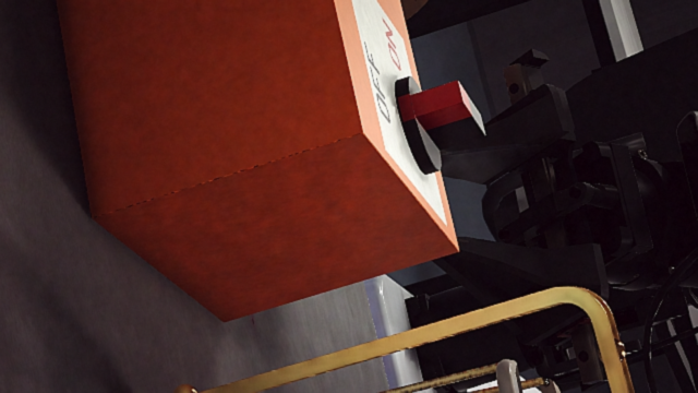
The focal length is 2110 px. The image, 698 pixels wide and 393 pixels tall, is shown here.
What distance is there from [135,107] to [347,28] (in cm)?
8.3

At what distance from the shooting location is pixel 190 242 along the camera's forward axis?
80.9cm

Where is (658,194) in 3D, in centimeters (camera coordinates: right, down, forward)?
(14.9, -0.1, 101.9)

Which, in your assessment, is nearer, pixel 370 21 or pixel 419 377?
pixel 370 21

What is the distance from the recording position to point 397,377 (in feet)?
3.985

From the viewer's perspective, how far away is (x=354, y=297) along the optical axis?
45.71 inches

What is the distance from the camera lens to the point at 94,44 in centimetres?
79.4

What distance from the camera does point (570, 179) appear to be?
3.303 feet

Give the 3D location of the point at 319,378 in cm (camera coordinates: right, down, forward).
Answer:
(-1.5, 8.9, 102.9)

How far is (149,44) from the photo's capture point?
0.787m

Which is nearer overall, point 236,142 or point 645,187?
point 236,142

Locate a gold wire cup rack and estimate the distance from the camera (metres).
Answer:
[614,360], 0.720 metres

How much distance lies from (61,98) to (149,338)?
9.6 centimetres

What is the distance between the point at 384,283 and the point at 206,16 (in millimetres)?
484

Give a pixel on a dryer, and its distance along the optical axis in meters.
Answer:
(224, 95), 0.770 meters

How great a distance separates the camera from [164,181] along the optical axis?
76.6 cm

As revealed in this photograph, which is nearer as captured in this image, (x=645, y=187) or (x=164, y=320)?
(x=164, y=320)

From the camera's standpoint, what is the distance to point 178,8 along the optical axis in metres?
0.788
